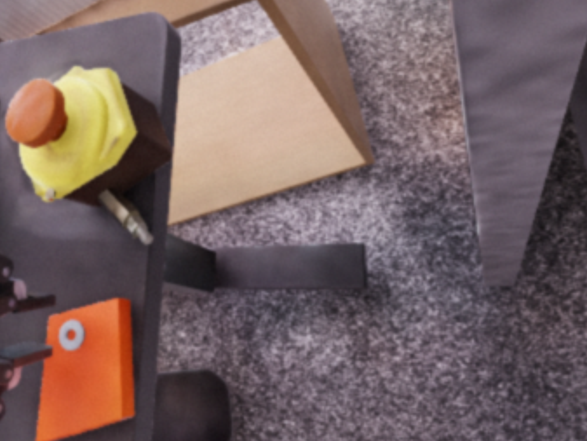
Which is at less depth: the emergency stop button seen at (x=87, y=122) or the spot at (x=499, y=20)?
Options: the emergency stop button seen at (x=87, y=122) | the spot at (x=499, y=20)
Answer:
the spot at (x=499, y=20)
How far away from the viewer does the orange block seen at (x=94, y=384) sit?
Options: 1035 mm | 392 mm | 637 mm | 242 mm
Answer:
392 mm
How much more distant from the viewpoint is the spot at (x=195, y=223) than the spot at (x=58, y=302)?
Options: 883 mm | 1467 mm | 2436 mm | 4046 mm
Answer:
883 mm
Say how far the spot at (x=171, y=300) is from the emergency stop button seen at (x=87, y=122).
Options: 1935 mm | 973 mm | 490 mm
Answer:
973 mm
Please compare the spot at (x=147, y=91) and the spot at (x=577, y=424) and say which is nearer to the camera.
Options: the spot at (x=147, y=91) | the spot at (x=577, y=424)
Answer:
the spot at (x=147, y=91)
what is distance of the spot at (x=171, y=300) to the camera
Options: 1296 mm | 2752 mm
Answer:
1296 mm
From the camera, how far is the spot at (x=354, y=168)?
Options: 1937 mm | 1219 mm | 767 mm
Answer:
1219 mm
